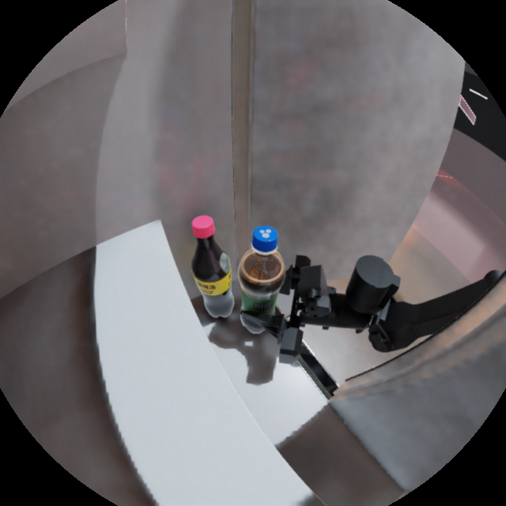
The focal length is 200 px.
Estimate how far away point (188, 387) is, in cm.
12.6
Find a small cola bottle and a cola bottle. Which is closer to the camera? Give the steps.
Small cola bottle: at (217, 294), depth ≈ 32.9 cm
Cola bottle: at (262, 292), depth ≈ 25.5 cm
Comparison: 25.5 < 32.9
Closer to the camera: cola bottle
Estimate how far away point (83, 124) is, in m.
0.131
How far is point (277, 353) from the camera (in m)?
0.360
